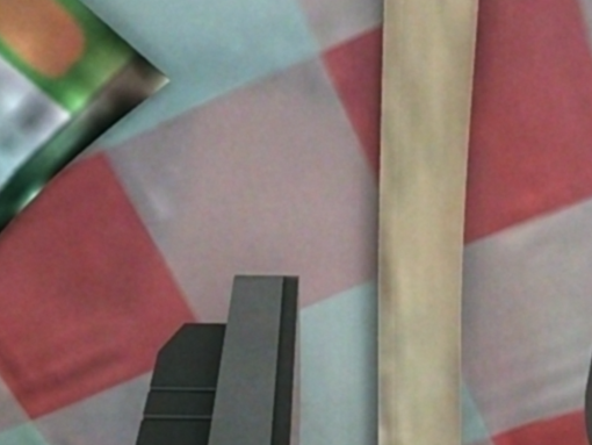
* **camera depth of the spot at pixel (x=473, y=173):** 0.174 metres
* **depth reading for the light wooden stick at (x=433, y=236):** 0.163 metres
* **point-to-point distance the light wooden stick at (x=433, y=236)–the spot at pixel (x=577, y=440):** 0.060 metres
